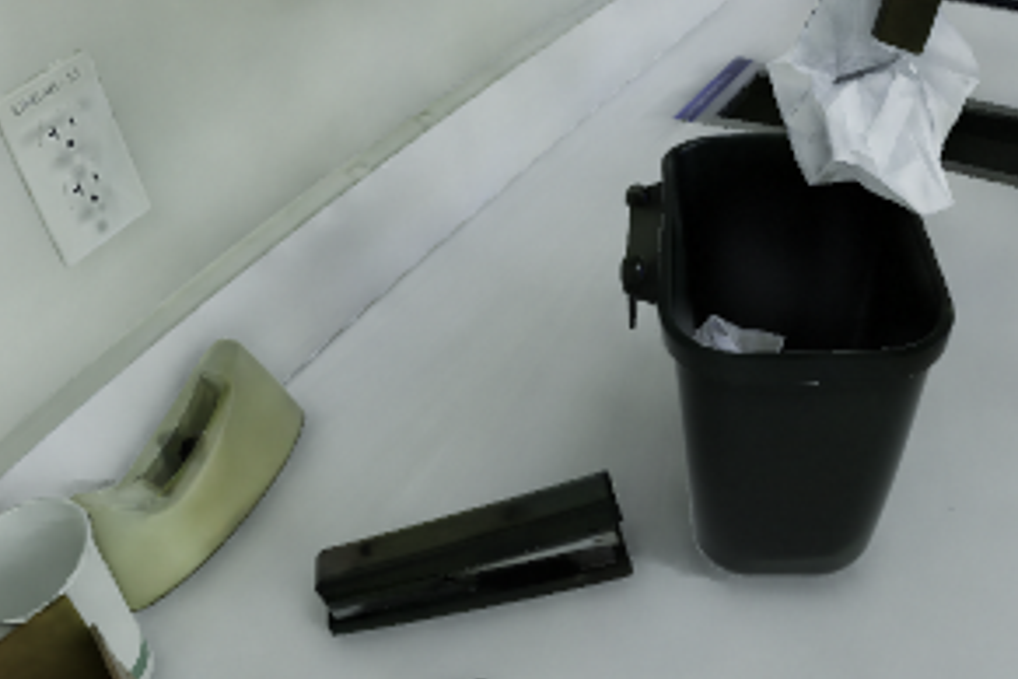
What's the overall length of the black stapler (cm)? Answer in a sentence.
=> In the real world, the longest dimension of the black stapler is about 15.8 cm.
